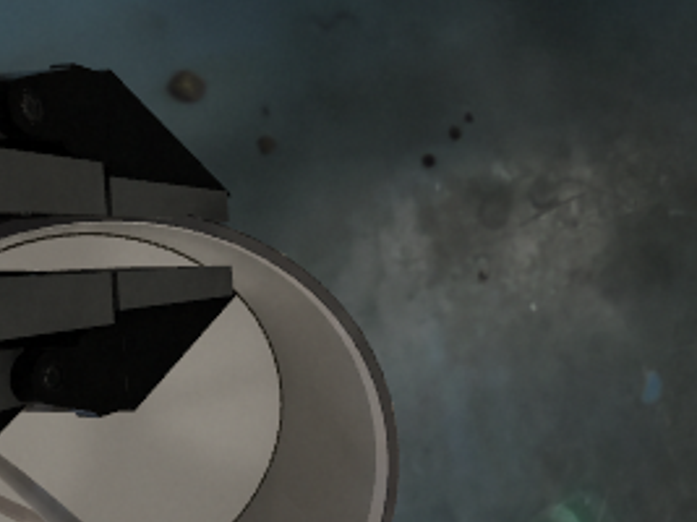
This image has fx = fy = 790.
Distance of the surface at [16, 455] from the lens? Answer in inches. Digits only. 8.7
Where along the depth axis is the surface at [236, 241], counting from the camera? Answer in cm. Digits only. 15.5
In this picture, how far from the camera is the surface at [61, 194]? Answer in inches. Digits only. 4.8
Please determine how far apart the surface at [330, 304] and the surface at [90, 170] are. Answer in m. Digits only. 0.052
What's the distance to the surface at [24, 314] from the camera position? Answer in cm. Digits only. 11.5
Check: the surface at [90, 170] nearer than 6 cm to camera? No
